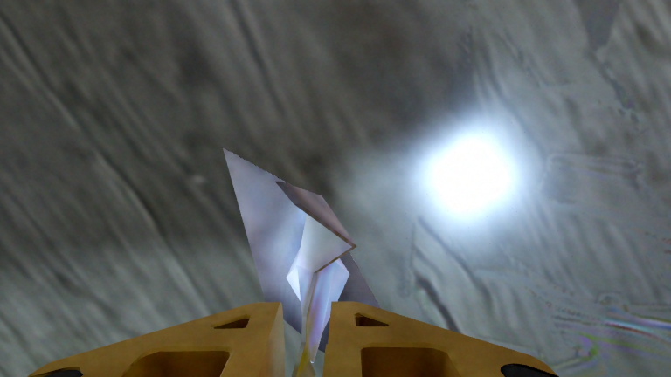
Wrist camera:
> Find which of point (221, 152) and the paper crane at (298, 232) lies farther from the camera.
point (221, 152)
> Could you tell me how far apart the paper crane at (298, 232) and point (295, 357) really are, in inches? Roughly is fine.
approx. 4 in
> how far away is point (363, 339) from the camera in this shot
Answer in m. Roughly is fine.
approx. 0.07 m
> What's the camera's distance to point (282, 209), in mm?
approx. 100 mm
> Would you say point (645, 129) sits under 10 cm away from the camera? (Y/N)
N
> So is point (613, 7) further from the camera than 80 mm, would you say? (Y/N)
Y
